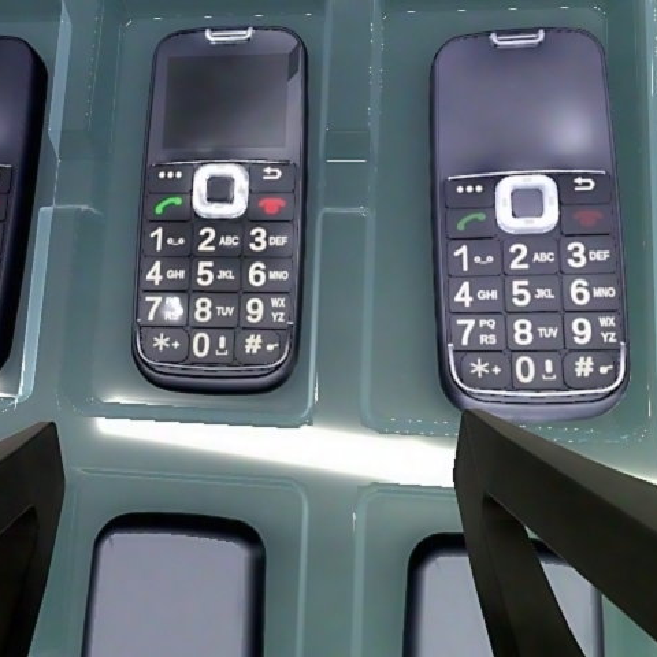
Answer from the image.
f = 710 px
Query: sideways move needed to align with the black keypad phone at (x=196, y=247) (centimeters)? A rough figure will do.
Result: About 2 cm to the left, I think.
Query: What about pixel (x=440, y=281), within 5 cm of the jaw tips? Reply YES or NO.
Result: NO
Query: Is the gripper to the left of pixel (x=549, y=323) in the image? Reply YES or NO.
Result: YES
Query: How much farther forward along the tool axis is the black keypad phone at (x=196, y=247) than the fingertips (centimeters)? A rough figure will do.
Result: Roughly 11 cm.
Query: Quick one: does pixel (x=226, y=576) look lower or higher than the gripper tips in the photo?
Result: Pixel (x=226, y=576) is lower in the photo.
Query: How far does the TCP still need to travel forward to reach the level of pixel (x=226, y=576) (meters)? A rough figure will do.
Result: 0.05 m ahead.
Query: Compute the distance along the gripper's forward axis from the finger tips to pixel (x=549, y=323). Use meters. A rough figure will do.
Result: Around 0.08 m forward.
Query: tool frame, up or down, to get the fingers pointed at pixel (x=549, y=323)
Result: Move down.
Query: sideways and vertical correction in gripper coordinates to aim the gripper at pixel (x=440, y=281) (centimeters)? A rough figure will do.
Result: It's 5 cm to the right and 1 cm down in the gripper's frame.
